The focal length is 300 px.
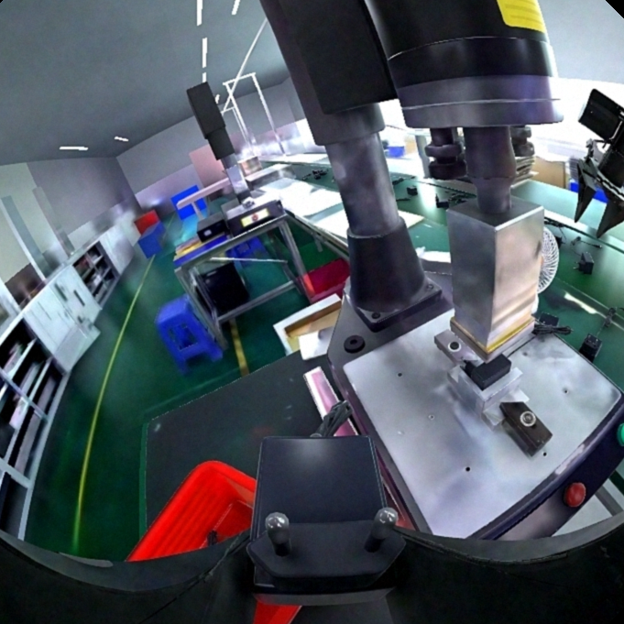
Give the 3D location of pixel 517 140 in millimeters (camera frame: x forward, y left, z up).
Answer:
(196, -187, 155)

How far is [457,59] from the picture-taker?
4.67 inches

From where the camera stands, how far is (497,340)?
10.96 inches

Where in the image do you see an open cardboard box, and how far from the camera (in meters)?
(290, 323), 1.090 meters

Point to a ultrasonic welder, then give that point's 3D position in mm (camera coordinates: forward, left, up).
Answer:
(488, 51), at (106, -105, 152)

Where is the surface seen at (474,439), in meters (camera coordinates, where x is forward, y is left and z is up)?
(0.328, -0.213, -0.165)

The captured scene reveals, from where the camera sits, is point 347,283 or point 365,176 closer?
point 365,176

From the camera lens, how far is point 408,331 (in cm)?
53.7

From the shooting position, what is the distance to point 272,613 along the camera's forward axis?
270 mm

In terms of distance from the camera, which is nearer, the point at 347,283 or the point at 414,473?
the point at 414,473

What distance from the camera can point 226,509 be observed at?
0.430 meters

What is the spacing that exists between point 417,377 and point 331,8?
1.653 ft

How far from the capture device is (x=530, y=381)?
35.4 cm

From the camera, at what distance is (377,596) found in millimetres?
55

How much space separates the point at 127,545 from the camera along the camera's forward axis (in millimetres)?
1012

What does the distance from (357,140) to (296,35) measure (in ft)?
0.633

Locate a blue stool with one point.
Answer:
(176, 312)

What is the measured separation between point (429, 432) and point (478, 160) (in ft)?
1.082

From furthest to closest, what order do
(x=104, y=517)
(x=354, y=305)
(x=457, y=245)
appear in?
1. (x=104, y=517)
2. (x=354, y=305)
3. (x=457, y=245)

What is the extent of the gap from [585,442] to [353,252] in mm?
500

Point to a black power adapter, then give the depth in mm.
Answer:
(480, 377), 335 mm
